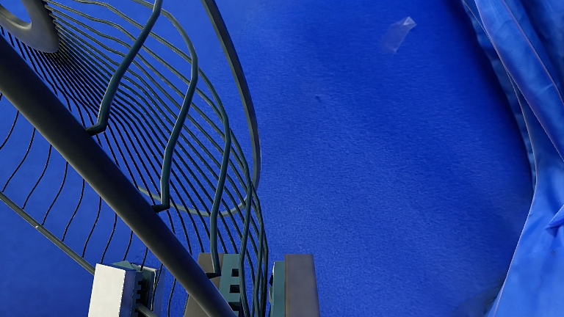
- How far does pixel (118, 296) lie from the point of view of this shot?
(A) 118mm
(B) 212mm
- (B) 212mm
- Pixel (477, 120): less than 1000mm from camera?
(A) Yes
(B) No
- (A) Yes
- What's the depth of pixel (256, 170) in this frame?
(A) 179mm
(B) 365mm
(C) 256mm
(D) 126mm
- (D) 126mm
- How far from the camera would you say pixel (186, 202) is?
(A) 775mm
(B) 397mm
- (B) 397mm
